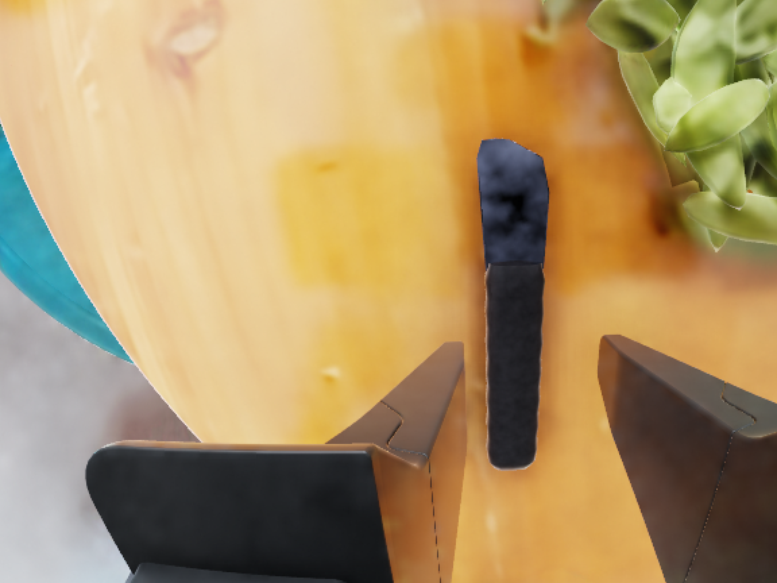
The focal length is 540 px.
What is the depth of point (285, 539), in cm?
4.3
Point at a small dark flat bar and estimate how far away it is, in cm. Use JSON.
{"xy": [515, 197], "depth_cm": 11.5}
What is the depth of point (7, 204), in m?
0.193
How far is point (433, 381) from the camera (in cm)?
8.7
